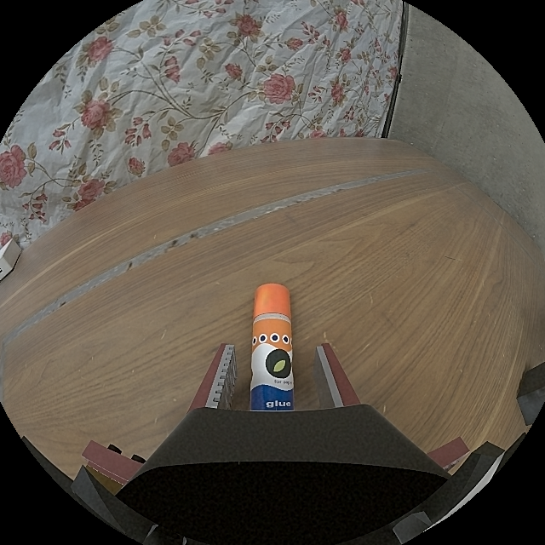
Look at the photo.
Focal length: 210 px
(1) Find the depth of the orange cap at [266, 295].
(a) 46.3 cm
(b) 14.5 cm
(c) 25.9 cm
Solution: (b) 14.5 cm
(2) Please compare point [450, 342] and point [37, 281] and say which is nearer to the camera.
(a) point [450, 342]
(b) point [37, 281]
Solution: (a) point [450, 342]
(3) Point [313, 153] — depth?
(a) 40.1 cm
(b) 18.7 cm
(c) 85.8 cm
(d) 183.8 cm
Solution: (a) 40.1 cm
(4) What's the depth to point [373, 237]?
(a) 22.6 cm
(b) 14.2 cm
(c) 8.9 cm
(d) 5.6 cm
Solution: (a) 22.6 cm
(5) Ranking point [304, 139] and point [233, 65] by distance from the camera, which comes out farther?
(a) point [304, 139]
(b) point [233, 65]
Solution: (a) point [304, 139]
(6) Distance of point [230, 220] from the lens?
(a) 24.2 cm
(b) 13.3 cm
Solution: (a) 24.2 cm
